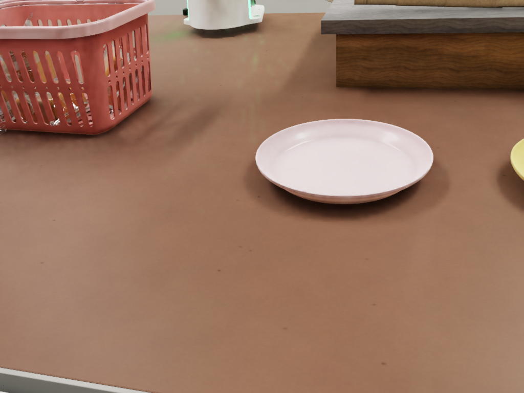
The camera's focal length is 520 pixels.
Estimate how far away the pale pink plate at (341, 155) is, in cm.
55.5
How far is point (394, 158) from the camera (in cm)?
59.2
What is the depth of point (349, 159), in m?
0.598
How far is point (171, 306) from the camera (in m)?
0.410
